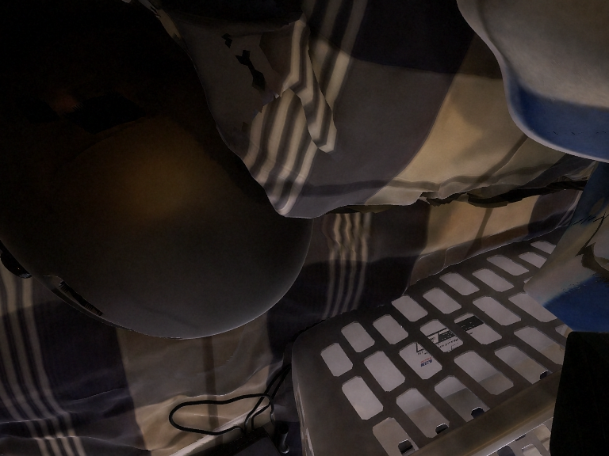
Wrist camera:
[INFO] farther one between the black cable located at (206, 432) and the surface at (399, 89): the black cable located at (206, 432)
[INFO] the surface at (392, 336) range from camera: 26.9 inches
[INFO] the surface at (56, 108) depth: 11.2 inches
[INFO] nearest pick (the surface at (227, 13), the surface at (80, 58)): the surface at (227, 13)
